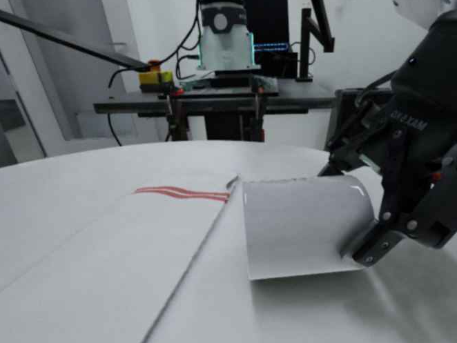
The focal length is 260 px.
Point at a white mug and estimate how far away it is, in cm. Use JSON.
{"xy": [290, 233], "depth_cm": 18.2}
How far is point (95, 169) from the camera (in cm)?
46.3
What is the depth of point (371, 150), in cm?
20.3
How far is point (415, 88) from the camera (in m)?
0.161
